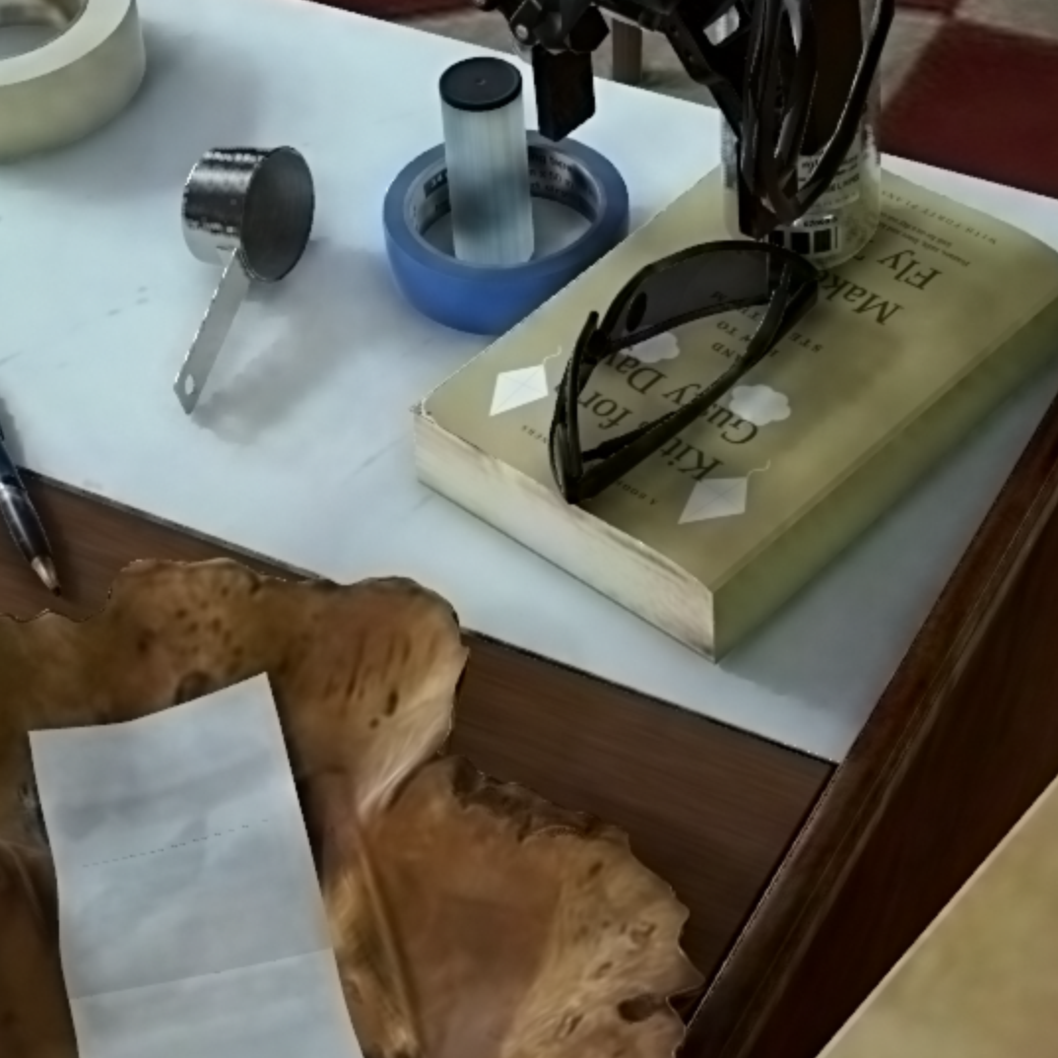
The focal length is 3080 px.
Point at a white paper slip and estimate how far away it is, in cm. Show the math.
Location: (121, 919)
Edges: (63, 970), (322, 905)
Size in the image = √((322 − 63)² + (970 − 905)²) = 267 px
Actual size ≈ 7.9 cm
Distance = focal length × actual size ÷ size in the image = 3080 × 7.9 ÷ 267 = 91.1 cm
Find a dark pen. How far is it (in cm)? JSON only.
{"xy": [18, 525], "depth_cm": 107.7}
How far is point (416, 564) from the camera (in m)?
1.057
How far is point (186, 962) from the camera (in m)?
0.910
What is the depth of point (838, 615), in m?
1.022
